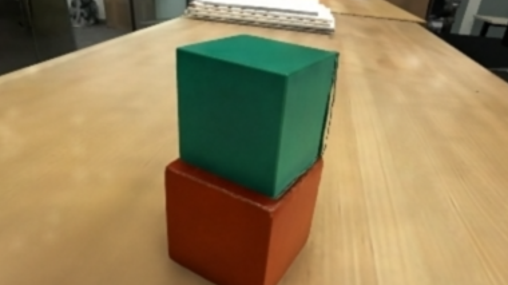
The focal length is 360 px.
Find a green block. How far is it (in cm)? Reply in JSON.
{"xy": [274, 118], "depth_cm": 11.3}
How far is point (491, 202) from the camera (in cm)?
23.1
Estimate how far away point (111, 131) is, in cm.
27.4
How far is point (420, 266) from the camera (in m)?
0.175
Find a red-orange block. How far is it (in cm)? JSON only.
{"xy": [214, 238], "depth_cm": 14.2}
